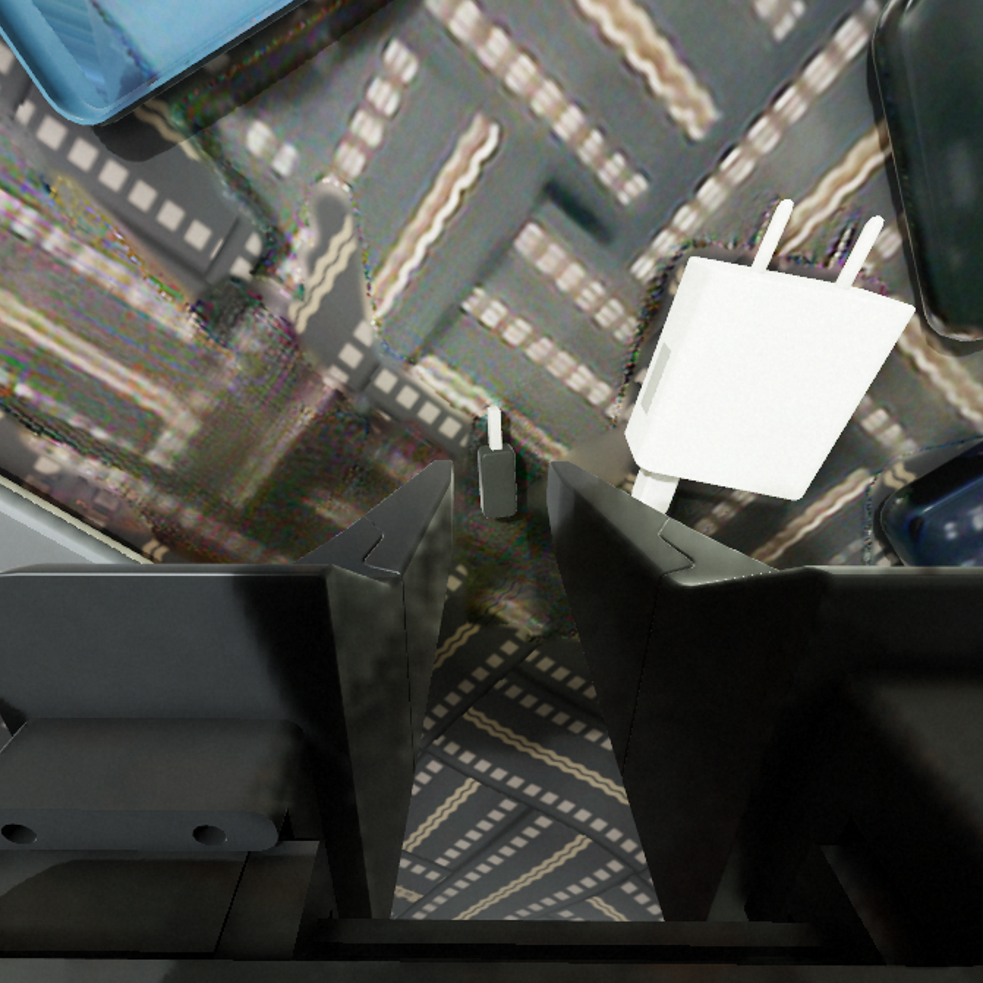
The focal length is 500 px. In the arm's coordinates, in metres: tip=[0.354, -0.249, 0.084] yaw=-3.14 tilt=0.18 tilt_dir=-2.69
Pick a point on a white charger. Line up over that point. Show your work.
White charger: pixel (791, 355)
Where the gripper would land: (465, 419)
Gap right in the picture ≈ 0.071 m
Gap up in the picture ≈ 0.027 m
Picture right, in the arm's axes = (cos(yaw), sin(yaw)) = (cos(-3.14), sin(-3.14)) = (-1.000, -0.002)
Picture up, in the arm's axes = (-sin(yaw), cos(yaw)) = (0.002, -1.000)
Move = gap right · picture right + gap up · picture up = 0.071 · (-1.000, -0.002) + 0.027 · (0.002, -1.000) = (-0.071, -0.027) m
Goal = tip + move = (0.354, -0.249) + (-0.071, -0.027) = (0.283, -0.276) m
Distance to move = √((-0.071)² + (-0.027)²) = 0.076 m
Lined up already (within 0.02 m)? 0.076 ≥ 0.02, so no
